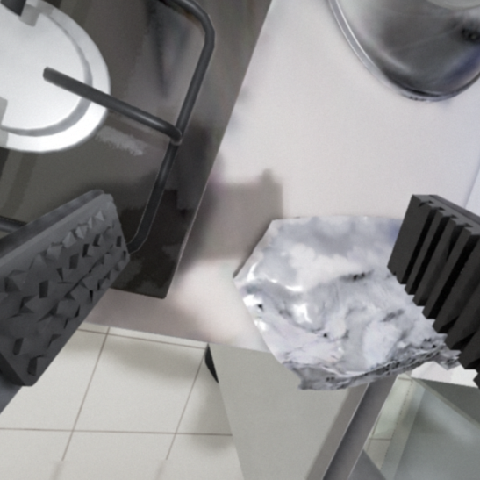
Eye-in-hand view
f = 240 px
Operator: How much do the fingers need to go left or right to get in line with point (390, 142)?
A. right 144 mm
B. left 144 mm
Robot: A. right 144 mm
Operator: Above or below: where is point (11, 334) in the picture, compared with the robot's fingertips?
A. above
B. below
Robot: B. below
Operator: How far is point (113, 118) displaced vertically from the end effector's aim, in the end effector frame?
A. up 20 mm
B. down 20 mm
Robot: A. up 20 mm
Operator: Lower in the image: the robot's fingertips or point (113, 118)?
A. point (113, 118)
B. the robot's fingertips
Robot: B. the robot's fingertips
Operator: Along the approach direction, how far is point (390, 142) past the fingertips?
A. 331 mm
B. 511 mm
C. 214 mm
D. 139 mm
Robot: C. 214 mm
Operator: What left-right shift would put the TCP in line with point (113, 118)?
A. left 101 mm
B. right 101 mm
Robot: A. left 101 mm
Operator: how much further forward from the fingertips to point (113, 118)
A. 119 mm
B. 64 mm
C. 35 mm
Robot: A. 119 mm
